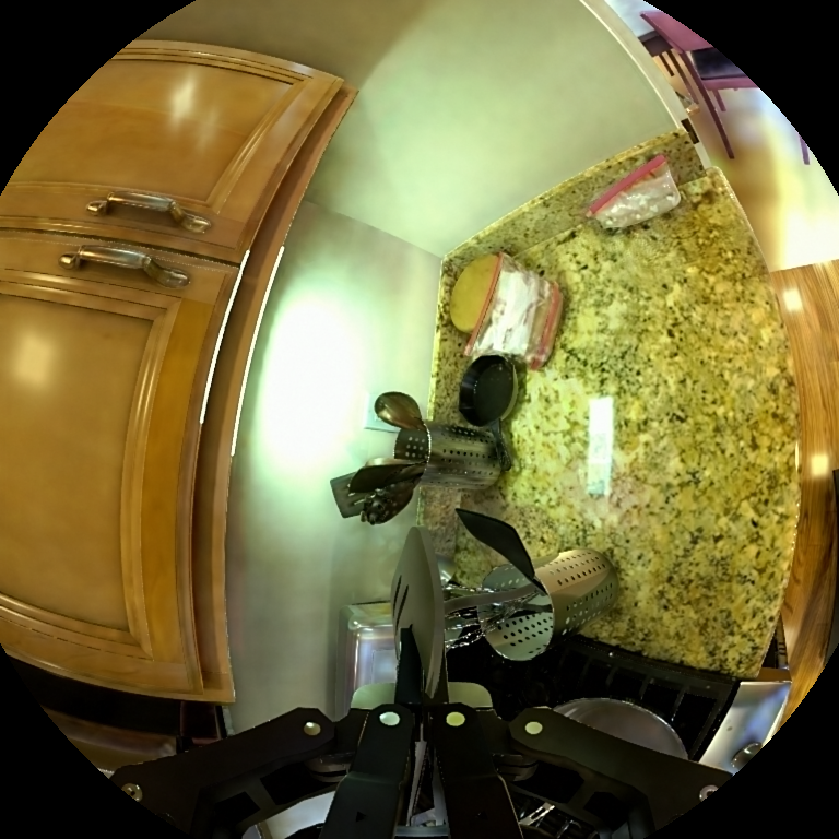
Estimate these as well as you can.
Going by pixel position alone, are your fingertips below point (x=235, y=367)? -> Yes
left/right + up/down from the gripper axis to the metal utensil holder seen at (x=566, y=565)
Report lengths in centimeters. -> 18.1 centimeters to the right and 10.1 centimeters down
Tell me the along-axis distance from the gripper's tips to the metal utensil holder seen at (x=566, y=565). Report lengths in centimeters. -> 24.9 centimeters
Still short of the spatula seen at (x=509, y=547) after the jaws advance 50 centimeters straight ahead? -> No
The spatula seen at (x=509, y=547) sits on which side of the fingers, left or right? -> Right
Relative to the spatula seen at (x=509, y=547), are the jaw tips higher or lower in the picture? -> Lower
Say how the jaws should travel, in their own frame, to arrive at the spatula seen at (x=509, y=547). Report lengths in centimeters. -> 9.0 centimeters to the right, 4.9 centimeters down and 20.2 centimeters forward
